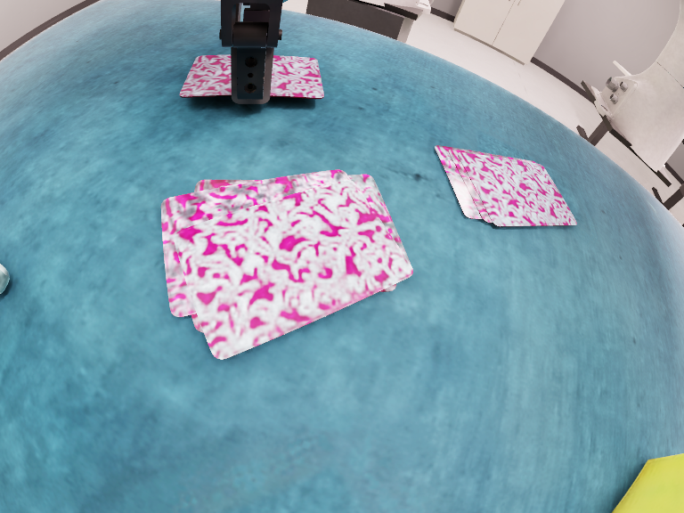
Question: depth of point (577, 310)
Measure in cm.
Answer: 14.9cm.

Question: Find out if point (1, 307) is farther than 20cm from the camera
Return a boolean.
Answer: False

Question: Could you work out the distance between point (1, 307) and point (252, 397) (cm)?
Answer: 12.5cm.

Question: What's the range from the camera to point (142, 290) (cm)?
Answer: 10.8cm.

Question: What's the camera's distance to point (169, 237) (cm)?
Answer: 12.0cm.

